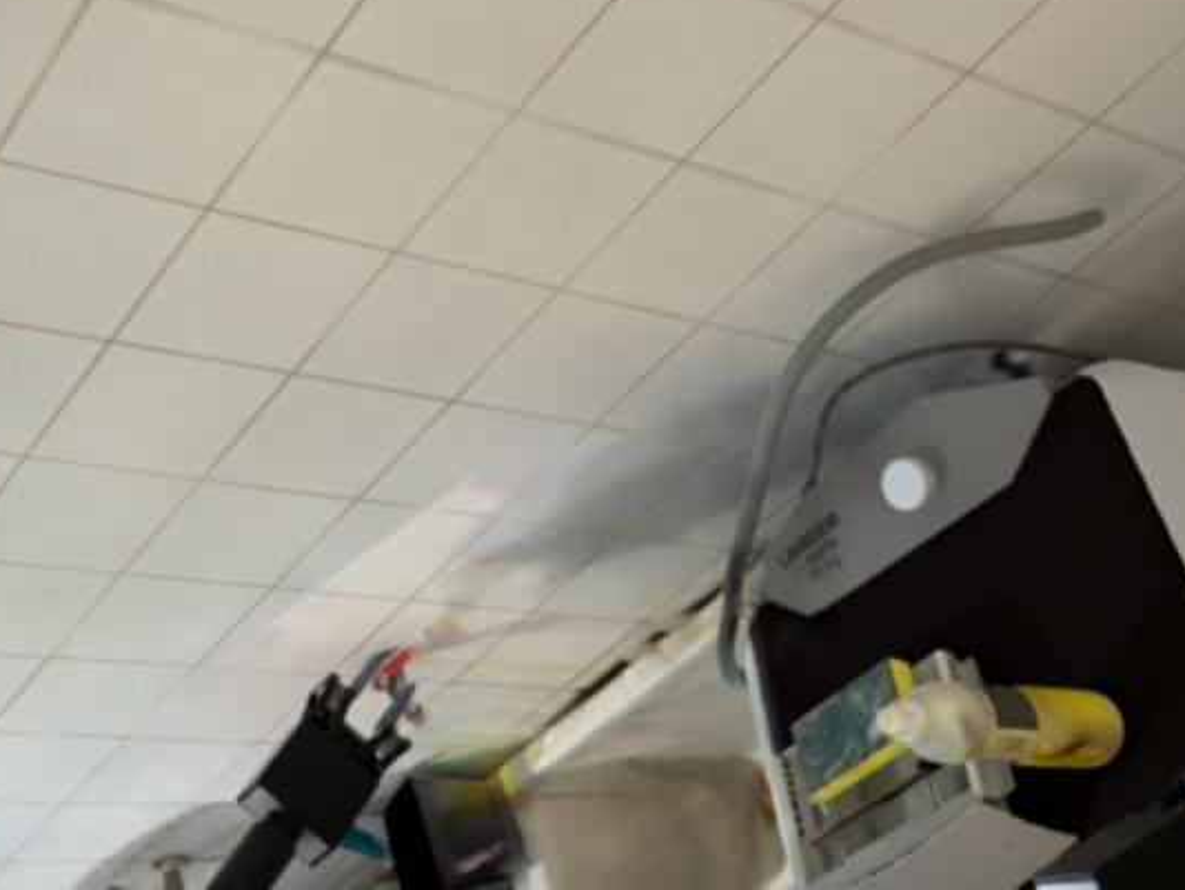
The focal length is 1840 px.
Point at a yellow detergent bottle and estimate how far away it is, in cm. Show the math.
Location: (1015, 715)
Edges: (1011, 763), (1014, 688)
Apparent span = √((1014 - 1011)² + (763 - 688)²) = 75 px
True span ≈ 5.3 cm
Distance = focal length × true span / apparent span = 1840 × 5.3 / 75 = 130.0 cm
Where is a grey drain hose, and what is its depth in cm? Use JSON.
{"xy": [1001, 240], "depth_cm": 145.2}
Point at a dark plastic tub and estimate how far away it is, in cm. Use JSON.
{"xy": [456, 824], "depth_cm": 211.5}
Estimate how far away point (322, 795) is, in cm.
162.7
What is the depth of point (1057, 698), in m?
1.343
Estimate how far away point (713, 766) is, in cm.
225.2
